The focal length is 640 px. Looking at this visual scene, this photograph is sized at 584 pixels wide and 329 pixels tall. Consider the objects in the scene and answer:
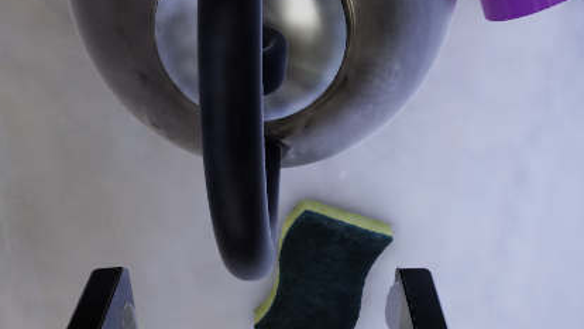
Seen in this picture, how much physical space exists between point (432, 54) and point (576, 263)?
0.190 metres

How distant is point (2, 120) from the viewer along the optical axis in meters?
0.417

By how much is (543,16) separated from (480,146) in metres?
0.091

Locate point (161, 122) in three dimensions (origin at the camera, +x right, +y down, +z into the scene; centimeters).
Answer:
(-5.9, -1.9, 28.8)

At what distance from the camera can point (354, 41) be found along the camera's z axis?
25.4 centimetres

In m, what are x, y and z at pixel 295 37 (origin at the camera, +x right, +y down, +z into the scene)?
(0.001, -0.048, 0.244)

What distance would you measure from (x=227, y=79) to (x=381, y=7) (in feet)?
0.373

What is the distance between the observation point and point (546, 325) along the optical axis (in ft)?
1.399

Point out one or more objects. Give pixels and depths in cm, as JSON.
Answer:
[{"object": "sponge", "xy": [318, 304], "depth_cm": 46.8}, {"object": "steel kettle", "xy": [229, 140], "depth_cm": 16.1}]

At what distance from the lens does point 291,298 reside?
1.525 ft

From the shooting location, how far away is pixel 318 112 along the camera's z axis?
271 mm

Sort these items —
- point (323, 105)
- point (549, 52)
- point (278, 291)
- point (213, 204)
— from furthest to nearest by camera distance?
1. point (278, 291)
2. point (549, 52)
3. point (323, 105)
4. point (213, 204)

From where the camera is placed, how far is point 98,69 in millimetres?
292

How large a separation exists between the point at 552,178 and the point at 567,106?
4.9cm

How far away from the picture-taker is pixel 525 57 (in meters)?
0.400

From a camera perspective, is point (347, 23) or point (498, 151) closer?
point (347, 23)

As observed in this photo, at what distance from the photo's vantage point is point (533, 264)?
1.451 ft

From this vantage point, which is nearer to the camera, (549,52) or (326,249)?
(549,52)
